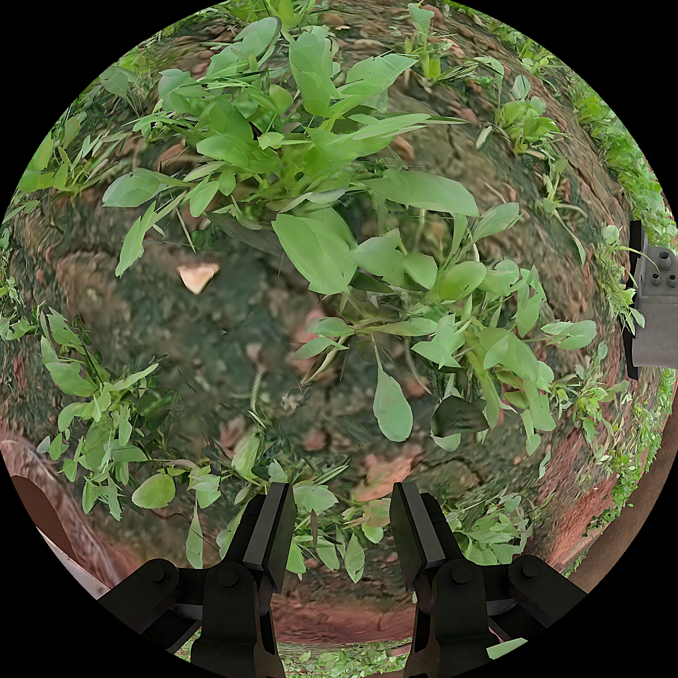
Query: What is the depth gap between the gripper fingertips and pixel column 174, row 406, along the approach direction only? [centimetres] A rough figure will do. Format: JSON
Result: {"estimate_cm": 4}
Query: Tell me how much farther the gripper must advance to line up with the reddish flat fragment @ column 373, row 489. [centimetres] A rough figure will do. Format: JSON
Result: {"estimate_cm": 5}
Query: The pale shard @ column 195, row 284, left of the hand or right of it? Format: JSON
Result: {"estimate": "left"}
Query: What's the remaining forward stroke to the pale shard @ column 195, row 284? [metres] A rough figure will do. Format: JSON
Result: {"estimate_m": 0.04}
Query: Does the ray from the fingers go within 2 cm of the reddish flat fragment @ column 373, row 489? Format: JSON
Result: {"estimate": false}
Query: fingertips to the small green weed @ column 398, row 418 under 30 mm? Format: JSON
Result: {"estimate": false}
